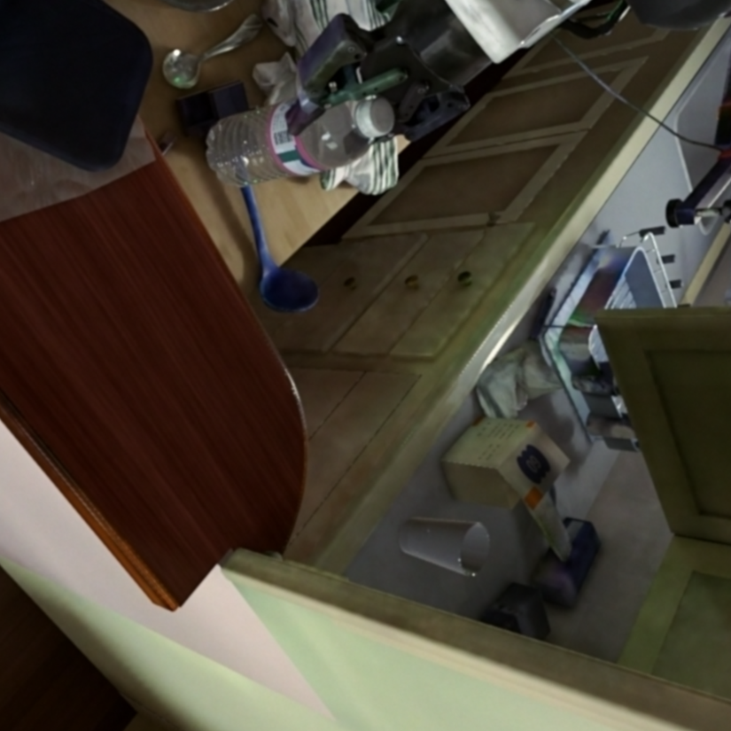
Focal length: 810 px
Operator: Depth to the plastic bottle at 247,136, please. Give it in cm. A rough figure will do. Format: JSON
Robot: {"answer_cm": 68}
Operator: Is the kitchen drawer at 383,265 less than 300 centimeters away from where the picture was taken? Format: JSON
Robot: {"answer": true}
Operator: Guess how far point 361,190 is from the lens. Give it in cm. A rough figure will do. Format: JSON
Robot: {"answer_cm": 118}
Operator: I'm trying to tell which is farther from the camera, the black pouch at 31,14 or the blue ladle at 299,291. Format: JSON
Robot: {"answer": "blue ladle"}
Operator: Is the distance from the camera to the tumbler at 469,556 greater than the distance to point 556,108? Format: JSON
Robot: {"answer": false}
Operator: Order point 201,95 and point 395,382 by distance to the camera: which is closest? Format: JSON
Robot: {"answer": "point 201,95"}
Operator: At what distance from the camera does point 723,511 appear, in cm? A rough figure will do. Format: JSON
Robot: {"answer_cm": 119}
